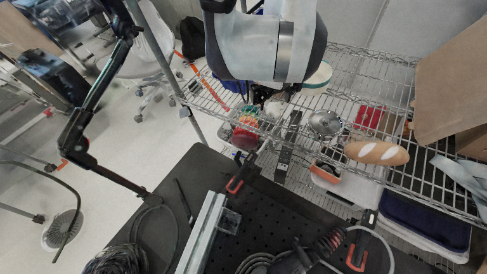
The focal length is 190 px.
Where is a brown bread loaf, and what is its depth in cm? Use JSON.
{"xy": [368, 155], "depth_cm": 46.0}
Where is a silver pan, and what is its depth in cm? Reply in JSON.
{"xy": [329, 118], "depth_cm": 54.7}
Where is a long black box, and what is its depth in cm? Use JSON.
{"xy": [283, 155], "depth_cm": 105.6}
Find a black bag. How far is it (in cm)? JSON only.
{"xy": [192, 26], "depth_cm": 188.4}
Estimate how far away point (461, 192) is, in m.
0.527
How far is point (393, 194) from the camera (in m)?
0.793
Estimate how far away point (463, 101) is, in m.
0.456
